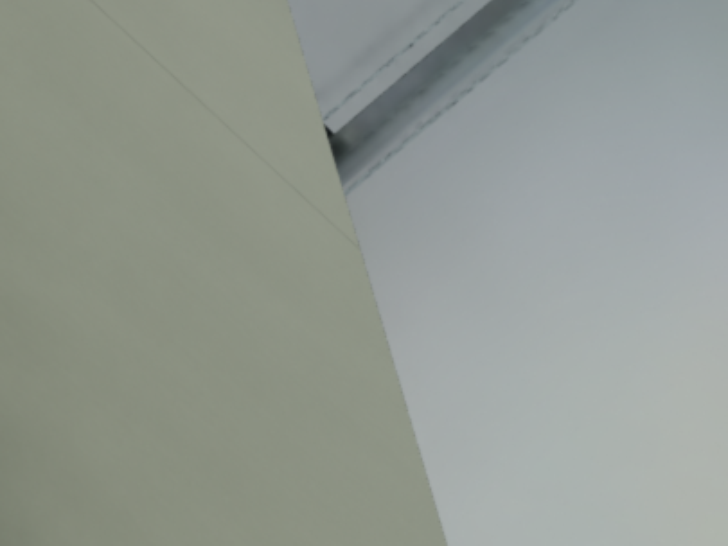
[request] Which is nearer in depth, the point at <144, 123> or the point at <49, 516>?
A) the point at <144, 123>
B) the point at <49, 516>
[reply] B
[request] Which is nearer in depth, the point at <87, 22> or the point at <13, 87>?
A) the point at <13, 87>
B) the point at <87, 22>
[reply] A
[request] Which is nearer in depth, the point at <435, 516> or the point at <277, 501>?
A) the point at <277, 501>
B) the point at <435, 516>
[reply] A
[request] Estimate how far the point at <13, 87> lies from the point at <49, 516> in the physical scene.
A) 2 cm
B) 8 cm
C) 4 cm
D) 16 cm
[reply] D
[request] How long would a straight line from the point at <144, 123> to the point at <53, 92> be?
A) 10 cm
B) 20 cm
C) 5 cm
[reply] C
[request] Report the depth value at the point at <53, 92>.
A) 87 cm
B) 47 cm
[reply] B
